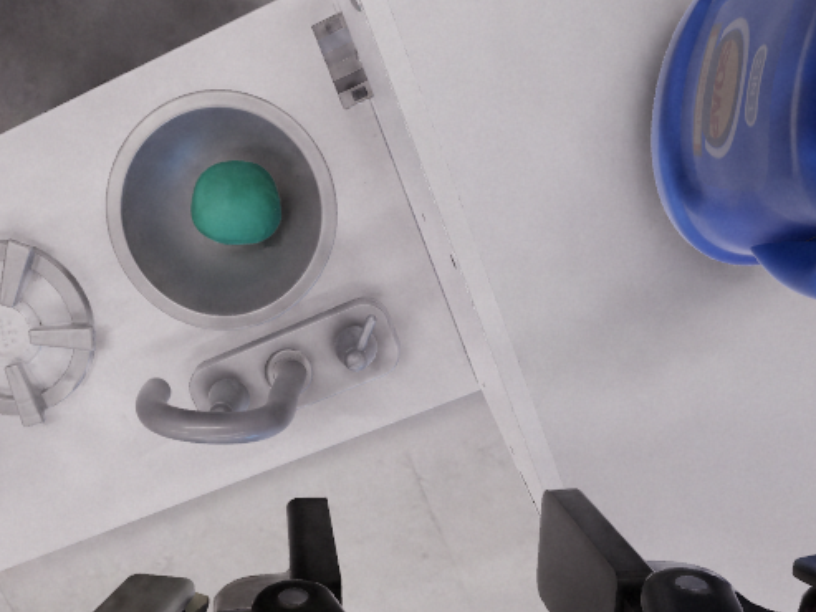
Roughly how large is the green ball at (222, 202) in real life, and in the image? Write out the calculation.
Physical size ≈ 6.5 cm
Opposite edges: (190, 202), (280, 202)
Apparent size = 280 - 190 = 90 px
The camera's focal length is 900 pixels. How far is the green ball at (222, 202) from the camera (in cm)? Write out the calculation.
Distance from the camera = focal length * physical size / apparent size = 900 * 6.5 / 90 = 65.0 cm
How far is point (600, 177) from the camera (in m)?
0.253
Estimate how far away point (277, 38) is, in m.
0.597
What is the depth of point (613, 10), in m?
0.239
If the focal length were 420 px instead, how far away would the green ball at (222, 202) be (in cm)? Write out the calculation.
Distance from the camera = focal length * physical size / apparent size = 420 * 6.5 / 90 = 30.3 cm
